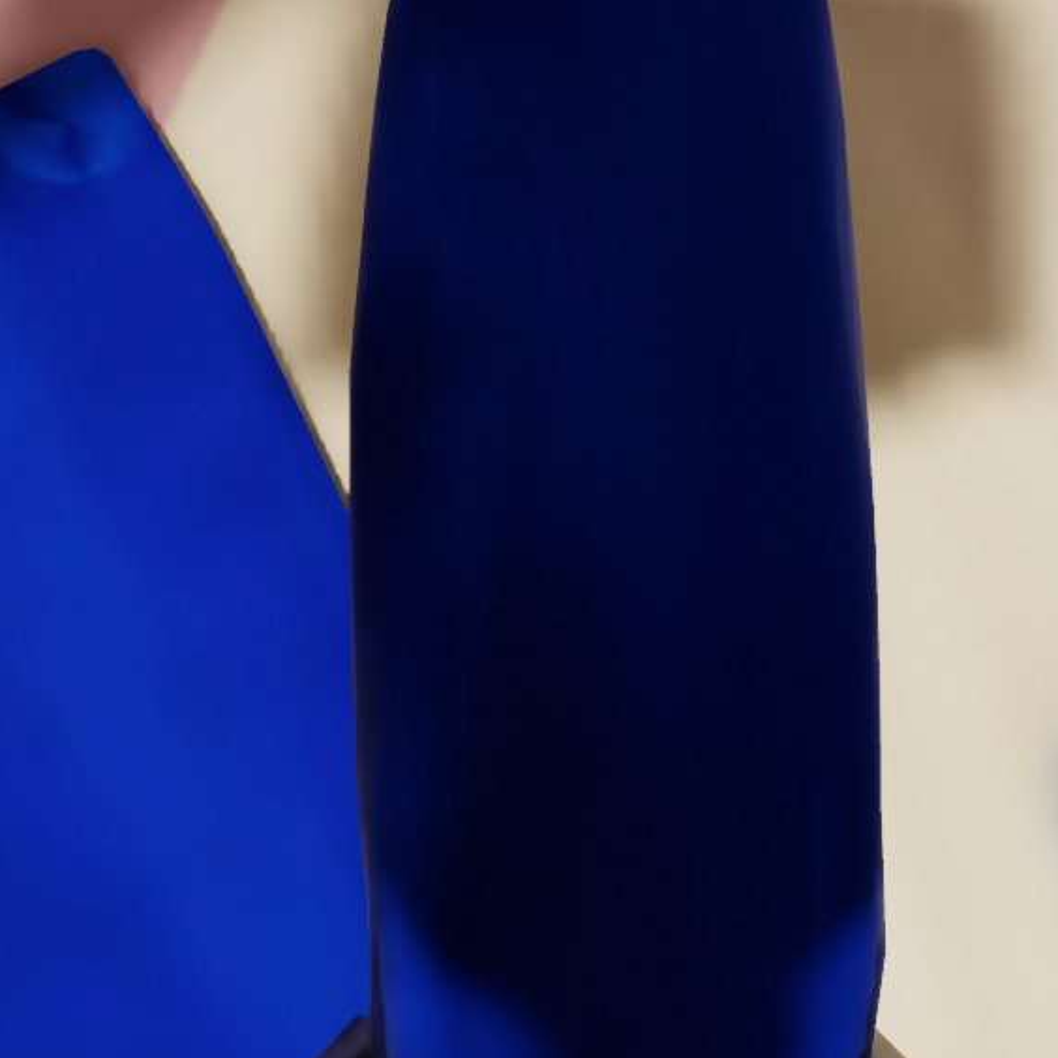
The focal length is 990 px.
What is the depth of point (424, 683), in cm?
9.3
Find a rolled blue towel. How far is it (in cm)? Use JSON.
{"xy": [683, 325], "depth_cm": 9.0}
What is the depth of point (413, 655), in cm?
9.5
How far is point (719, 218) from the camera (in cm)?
9.1
